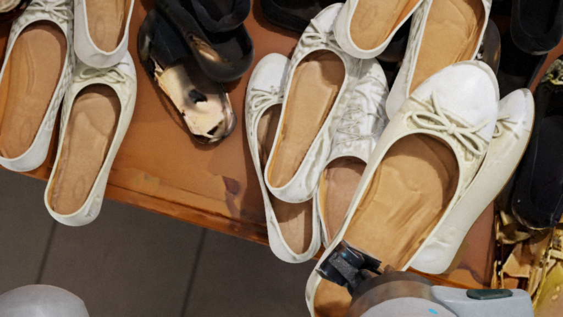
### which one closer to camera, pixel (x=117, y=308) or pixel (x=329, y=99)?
pixel (x=329, y=99)

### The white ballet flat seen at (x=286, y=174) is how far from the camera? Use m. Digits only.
1.32

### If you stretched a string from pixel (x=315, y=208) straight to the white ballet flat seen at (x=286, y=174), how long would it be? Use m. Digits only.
0.05

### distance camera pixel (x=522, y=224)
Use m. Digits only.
1.38

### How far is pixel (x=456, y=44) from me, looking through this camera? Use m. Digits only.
1.32

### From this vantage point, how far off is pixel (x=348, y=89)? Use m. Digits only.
1.32

